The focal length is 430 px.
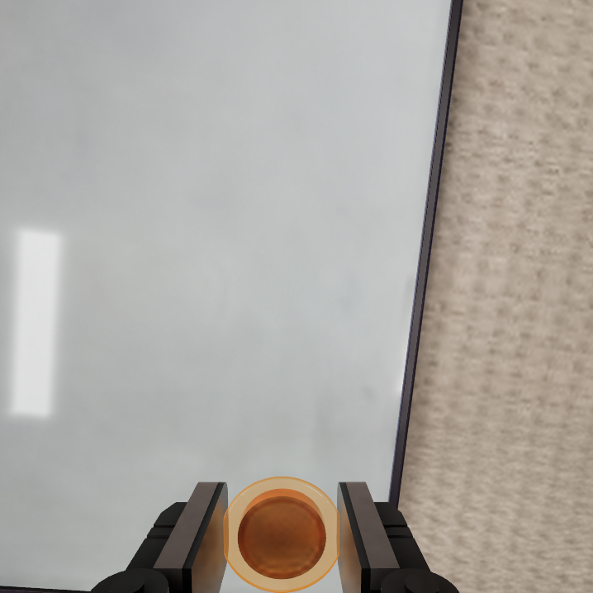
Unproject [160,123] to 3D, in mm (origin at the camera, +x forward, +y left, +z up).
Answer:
(155, 46, 57)

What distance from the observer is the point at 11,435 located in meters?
0.16

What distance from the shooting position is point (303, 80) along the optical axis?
0.508 feet

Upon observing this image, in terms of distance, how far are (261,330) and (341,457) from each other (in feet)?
0.18

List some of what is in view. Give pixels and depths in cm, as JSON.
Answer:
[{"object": "small orange disc", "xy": [266, 514], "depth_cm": 9.9}]

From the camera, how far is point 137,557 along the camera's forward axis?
0.256 ft

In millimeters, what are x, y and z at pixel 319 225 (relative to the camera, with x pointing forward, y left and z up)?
(156, -8, 24)

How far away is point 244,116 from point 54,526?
0.17 metres

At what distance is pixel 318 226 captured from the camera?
0.16 metres

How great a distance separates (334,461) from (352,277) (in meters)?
0.07

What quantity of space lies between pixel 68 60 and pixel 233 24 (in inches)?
2.21

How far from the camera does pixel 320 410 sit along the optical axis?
0.516 ft

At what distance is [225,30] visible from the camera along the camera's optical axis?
0.15 m

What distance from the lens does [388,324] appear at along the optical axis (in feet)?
0.52

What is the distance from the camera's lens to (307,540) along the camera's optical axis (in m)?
0.10
